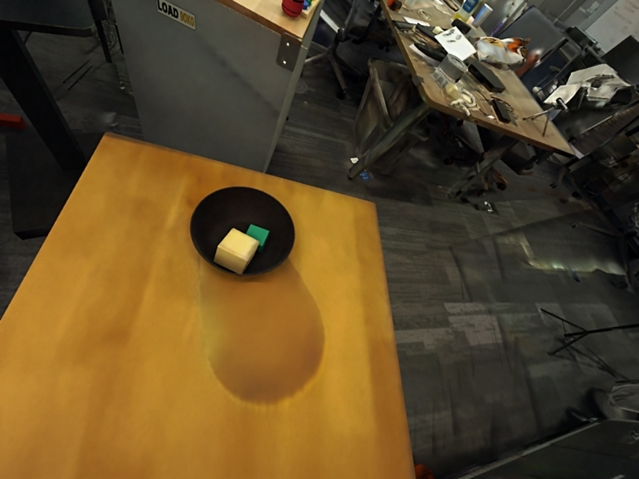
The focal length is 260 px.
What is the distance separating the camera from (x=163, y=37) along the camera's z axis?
0.67m

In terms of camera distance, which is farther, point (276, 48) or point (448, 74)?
point (448, 74)

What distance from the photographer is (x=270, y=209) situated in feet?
1.65

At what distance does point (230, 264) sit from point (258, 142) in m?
0.61

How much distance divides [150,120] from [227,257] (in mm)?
785

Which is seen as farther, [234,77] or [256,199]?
[234,77]

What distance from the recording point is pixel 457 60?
4.217 feet

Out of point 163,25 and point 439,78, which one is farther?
point 439,78

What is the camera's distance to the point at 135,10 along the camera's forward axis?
63.1 cm

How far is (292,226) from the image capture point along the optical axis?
0.47 m

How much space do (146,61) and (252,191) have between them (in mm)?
604

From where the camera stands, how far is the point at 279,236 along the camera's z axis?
19.74 inches

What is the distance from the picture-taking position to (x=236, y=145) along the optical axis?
0.93 metres

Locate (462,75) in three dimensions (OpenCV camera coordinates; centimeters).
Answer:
(69.7, -80.1, 126.3)

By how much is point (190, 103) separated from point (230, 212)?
0.56 m

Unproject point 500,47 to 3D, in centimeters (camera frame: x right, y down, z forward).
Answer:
(119.6, -127.0, 170.4)

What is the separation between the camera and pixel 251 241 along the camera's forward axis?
450 mm

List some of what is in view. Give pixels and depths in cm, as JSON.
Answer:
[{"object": "grey tape roll", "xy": [455, 69], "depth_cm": 123.2}, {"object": "snack bag", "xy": [491, 55], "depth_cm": 174.8}, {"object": "pale yellow block", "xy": [228, 252], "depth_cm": 41.5}]
